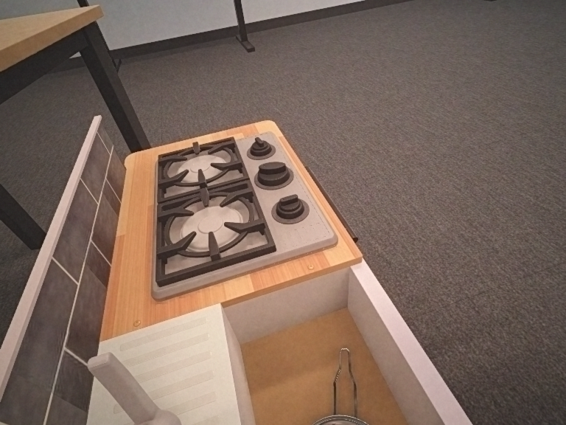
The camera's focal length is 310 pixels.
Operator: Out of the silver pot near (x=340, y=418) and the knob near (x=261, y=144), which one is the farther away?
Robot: The knob is the more distant one.
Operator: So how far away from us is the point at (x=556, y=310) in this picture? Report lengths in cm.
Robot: 79.3 centimeters or so.
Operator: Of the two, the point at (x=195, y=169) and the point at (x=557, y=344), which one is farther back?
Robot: The point at (x=557, y=344) is the more distant one.
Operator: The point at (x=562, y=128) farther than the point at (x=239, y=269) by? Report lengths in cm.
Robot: 106.1 centimeters behind.
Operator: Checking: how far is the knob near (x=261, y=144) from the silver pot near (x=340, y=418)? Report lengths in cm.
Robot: I get 36.9 centimeters.
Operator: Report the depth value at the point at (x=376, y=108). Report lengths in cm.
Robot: Somewhere near 174.7 centimeters.
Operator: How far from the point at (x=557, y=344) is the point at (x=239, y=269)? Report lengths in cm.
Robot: Roughly 84.8 centimeters.
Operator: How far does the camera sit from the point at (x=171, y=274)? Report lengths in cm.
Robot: I'd say 32.4 centimeters.
